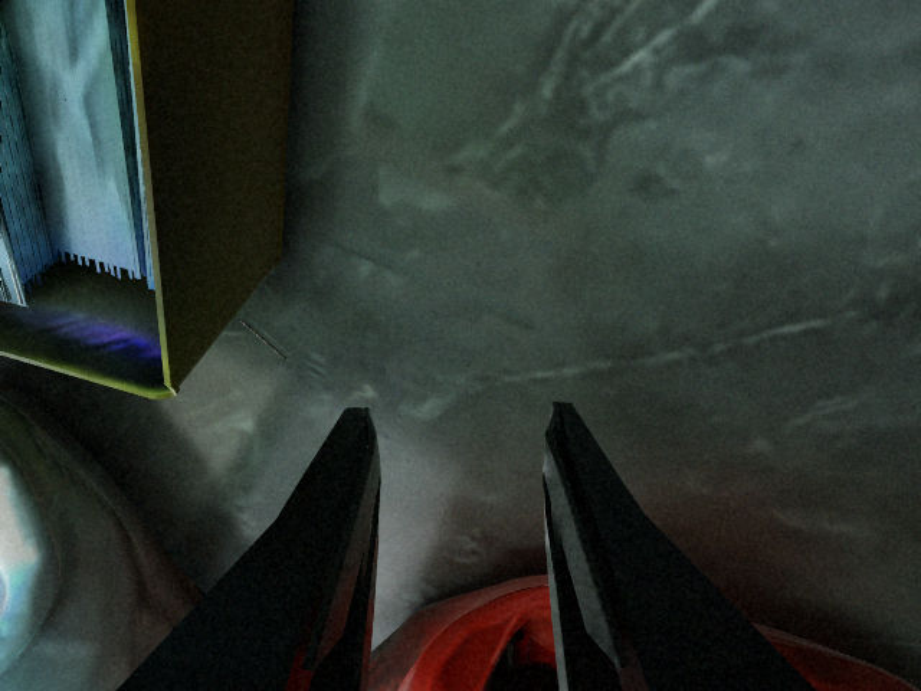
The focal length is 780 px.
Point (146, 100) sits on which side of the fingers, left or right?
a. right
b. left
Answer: b
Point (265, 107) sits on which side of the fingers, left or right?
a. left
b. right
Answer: a
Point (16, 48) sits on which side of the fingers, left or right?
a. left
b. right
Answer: a
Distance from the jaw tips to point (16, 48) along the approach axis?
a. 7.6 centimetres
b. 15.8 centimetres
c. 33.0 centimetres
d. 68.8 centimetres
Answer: a
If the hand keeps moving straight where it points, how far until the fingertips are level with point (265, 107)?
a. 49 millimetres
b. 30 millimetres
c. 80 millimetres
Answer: c
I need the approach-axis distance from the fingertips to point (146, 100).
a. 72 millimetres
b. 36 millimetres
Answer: b
